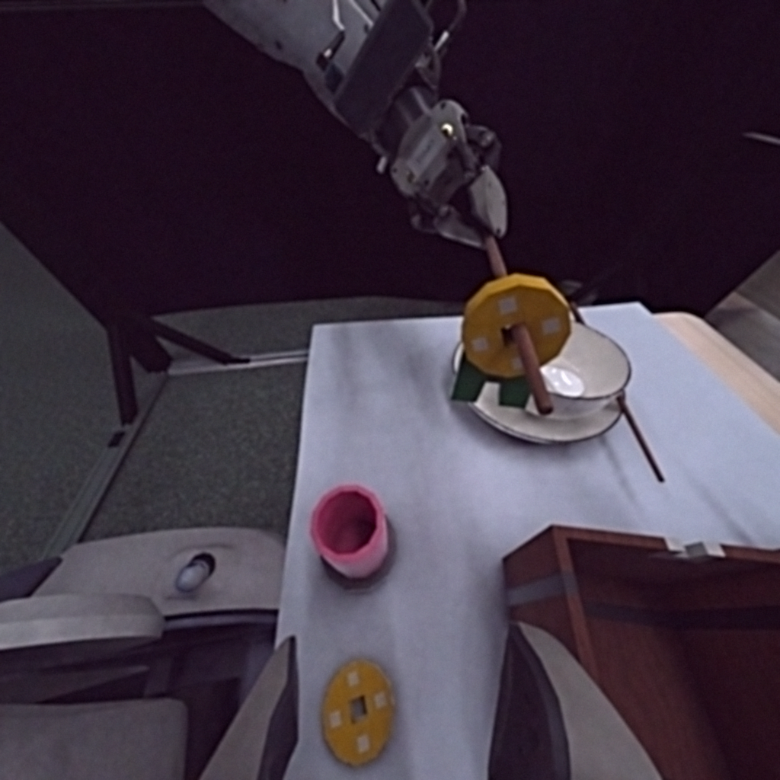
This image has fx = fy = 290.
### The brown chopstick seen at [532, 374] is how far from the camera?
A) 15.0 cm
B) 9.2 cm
B

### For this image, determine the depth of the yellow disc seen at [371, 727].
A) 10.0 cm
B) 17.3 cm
B

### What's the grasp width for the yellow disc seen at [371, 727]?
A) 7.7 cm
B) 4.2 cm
B

